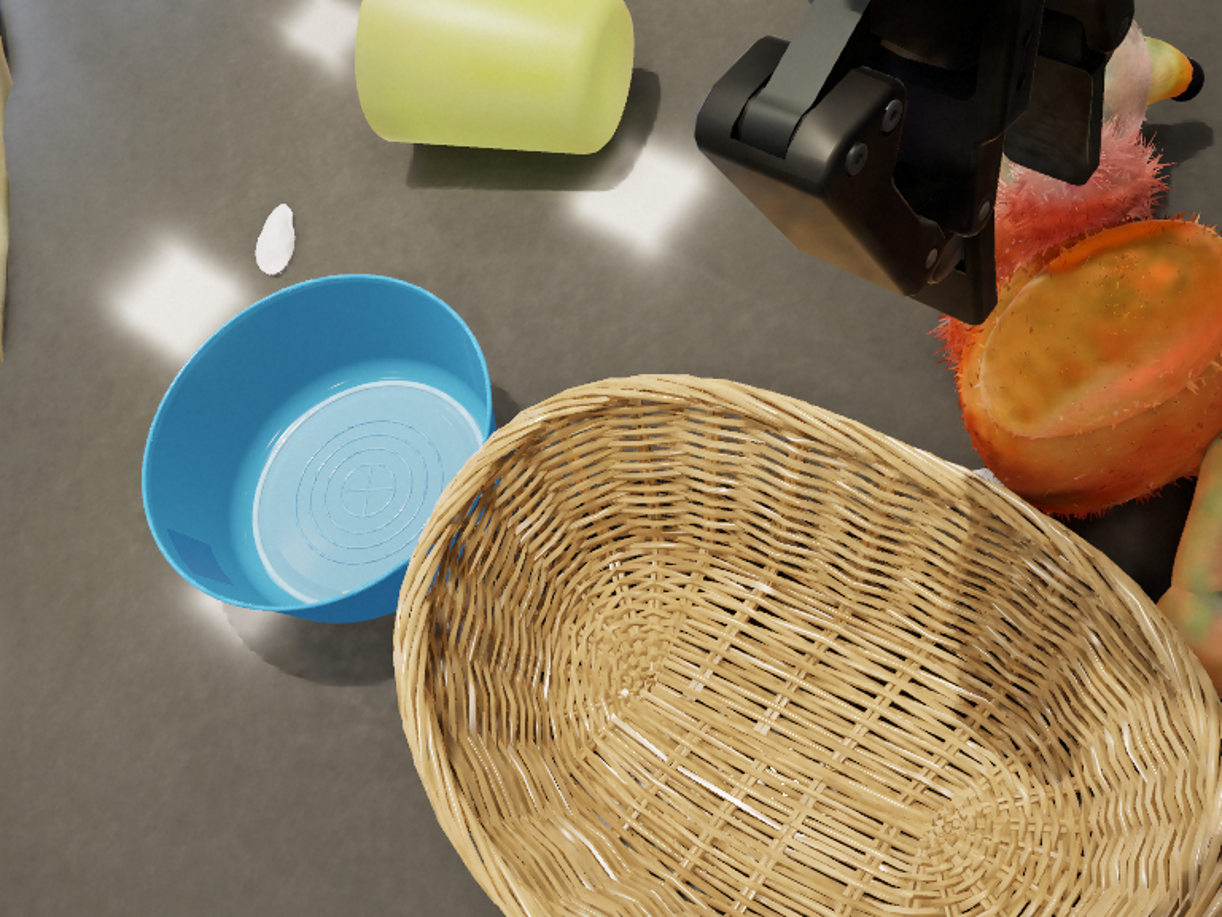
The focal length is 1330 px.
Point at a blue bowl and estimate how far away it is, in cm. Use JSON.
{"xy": [274, 444], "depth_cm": 47.8}
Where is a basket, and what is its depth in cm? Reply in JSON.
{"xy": [552, 846], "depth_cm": 35.4}
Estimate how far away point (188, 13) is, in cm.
59.7
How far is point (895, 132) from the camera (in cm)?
21.4
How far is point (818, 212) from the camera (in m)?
0.22
